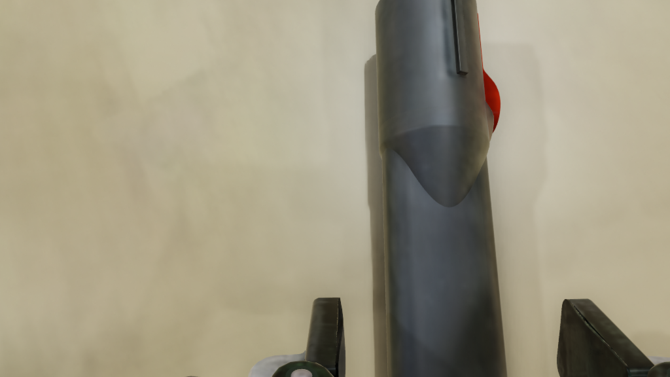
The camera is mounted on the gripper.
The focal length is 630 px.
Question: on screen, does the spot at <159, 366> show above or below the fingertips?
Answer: Below

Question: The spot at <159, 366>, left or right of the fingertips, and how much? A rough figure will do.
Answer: Left 8 cm

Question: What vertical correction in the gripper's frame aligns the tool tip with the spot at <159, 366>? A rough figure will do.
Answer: Down 2 cm

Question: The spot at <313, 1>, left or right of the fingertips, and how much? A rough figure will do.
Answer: Left 4 cm

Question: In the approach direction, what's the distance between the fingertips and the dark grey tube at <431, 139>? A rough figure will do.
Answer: 2 cm

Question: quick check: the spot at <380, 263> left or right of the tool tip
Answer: Left

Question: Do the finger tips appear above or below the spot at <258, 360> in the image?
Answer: Above

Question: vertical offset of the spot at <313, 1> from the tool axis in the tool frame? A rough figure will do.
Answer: Up 9 cm

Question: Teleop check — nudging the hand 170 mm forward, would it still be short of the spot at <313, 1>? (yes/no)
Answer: No

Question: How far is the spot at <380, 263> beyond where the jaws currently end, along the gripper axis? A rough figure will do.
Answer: 3 cm

